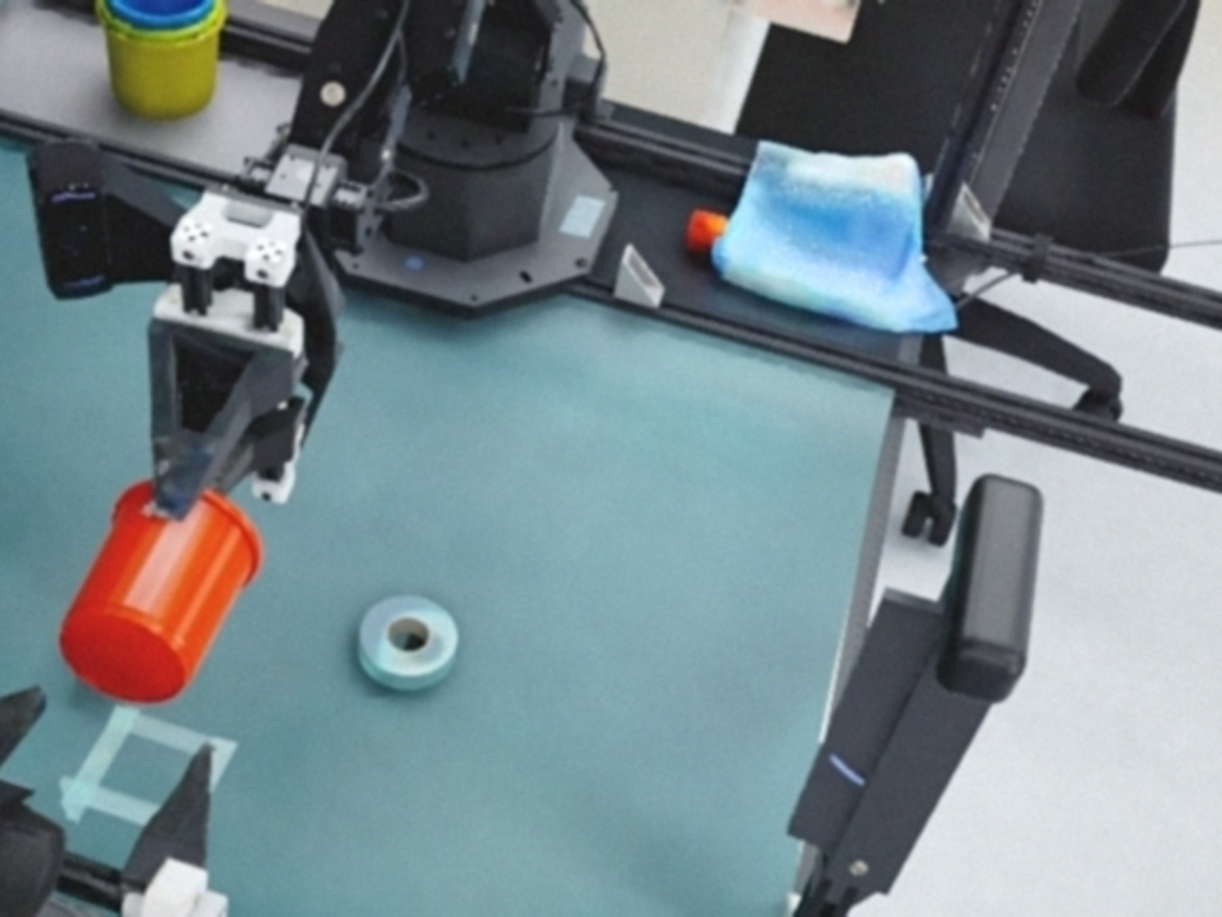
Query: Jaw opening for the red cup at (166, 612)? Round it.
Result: A grasp on the red cup at (166, 612) requires a jaw opening of about 0.05 m.
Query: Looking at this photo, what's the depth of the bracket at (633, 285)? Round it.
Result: The distance between the lens and the bracket at (633, 285) is 1.16 m.
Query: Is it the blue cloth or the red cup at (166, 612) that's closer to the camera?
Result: Out of the blue cloth and the red cup at (166, 612), closest to the camera is the red cup.
